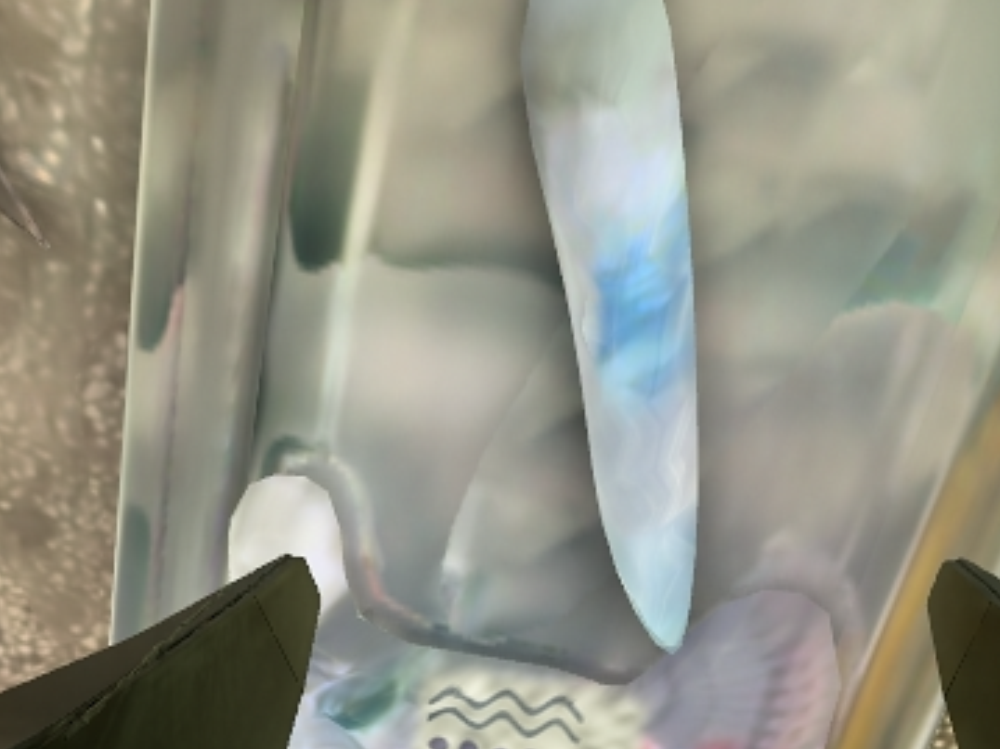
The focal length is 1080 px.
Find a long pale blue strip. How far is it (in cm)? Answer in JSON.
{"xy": [586, 68], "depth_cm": 21.4}
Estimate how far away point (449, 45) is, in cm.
22.3
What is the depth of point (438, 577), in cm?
27.2
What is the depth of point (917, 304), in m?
0.242
